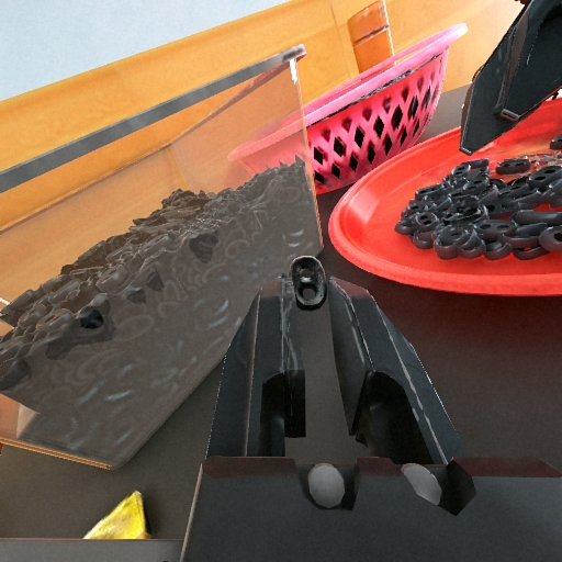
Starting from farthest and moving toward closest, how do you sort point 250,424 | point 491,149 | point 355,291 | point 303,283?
point 491,149 > point 303,283 > point 355,291 > point 250,424

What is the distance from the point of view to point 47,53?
1.027 ft

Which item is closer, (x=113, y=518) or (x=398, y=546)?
(x=398, y=546)

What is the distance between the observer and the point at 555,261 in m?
0.14

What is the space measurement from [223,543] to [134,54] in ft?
1.66

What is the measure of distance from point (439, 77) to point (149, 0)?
0.38 meters

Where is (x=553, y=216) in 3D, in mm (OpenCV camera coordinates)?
(139, -33, 139)

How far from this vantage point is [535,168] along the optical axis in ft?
0.66

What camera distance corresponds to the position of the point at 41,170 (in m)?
0.10

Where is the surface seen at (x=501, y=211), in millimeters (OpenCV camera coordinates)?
(136, -43, 169)

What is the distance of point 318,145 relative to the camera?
0.962 feet

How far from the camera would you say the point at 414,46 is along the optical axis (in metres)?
0.39

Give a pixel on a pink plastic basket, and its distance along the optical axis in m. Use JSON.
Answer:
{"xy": [433, 69], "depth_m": 0.279}

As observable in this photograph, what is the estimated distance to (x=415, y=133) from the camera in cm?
32.1

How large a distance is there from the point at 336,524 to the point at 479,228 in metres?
0.18

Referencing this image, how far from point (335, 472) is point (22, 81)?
47.1cm

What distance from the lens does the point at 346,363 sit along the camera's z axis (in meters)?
0.07

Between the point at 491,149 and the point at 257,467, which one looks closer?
the point at 257,467
